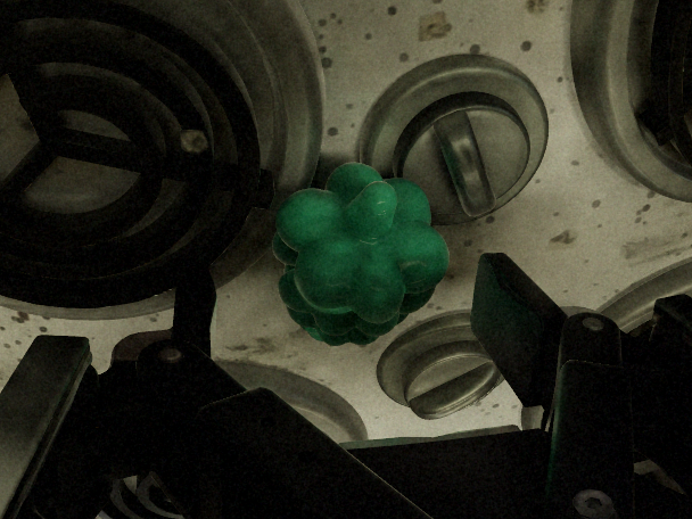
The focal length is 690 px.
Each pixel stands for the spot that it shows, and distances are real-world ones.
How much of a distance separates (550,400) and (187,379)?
0.245 feet

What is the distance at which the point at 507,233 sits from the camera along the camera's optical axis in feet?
0.701

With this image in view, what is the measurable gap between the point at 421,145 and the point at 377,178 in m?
0.015

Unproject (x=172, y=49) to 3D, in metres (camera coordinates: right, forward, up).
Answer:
(-0.036, 0.137, 0.044)

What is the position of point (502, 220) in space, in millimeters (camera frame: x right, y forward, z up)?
(48, 209, 11)

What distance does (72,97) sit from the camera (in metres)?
0.140

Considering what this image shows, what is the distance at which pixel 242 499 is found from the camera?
10.0cm

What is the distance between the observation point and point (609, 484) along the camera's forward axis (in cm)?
8.3

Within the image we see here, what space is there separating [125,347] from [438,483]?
2.59 inches

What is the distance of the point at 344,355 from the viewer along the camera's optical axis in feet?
0.793

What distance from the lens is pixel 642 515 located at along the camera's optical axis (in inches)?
3.38

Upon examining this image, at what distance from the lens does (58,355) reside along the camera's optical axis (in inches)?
4.10

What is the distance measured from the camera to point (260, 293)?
0.705 ft

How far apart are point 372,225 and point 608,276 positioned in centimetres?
12.1

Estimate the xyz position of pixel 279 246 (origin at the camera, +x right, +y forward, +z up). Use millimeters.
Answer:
(-17, 175, 3)

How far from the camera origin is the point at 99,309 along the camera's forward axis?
194 mm

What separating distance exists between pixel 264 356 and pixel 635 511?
0.165m

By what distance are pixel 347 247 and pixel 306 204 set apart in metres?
0.014
